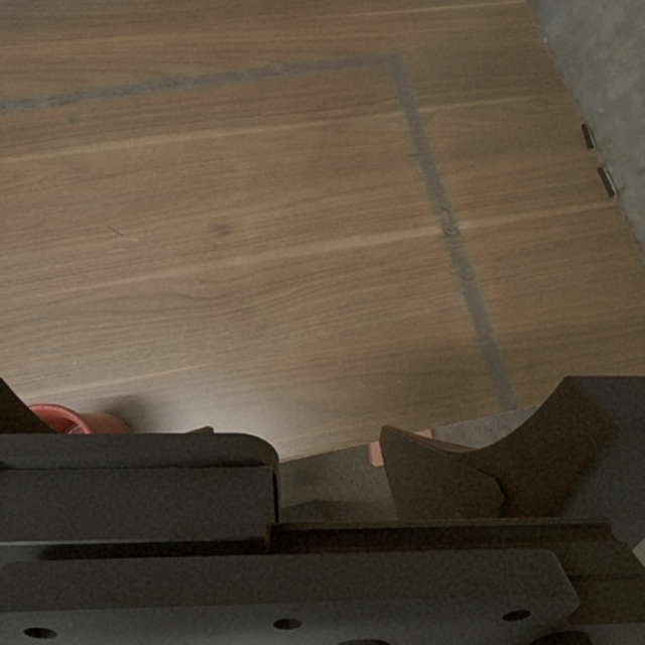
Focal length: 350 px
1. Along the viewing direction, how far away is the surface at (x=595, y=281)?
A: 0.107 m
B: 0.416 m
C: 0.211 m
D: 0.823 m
B
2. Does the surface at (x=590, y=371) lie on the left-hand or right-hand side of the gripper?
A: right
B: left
A
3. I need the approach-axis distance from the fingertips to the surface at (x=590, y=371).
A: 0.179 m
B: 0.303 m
A
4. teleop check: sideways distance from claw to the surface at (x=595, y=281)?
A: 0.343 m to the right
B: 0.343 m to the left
A
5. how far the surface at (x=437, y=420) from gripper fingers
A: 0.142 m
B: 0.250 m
B
